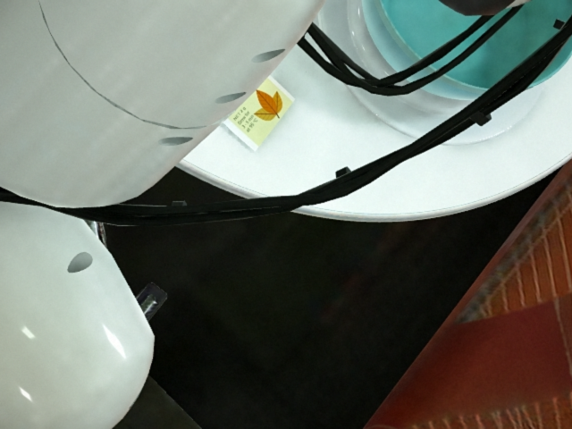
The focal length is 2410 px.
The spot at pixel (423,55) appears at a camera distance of 1.77 meters.
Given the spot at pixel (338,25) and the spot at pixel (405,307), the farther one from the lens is the spot at pixel (405,307).
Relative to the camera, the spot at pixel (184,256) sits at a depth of 2.50 meters.
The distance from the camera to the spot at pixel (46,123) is 1.03 meters.
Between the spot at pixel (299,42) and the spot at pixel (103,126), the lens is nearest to the spot at pixel (103,126).
